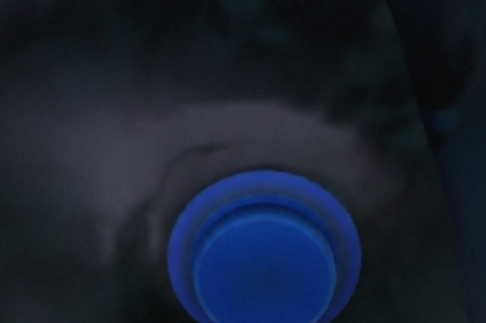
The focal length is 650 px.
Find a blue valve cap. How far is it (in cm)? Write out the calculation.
Location: (253, 243)
Edge pixels: (193, 266), (334, 266)
Size in pixels = 334 - 193 = 141 px
Real size: about 3.6 cm
Depth = focal length * real size / size in pixels = 650 * 3.6 / 141 = 16.6 cm
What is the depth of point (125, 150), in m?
0.161
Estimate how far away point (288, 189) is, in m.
0.168
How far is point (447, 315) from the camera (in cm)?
17.6
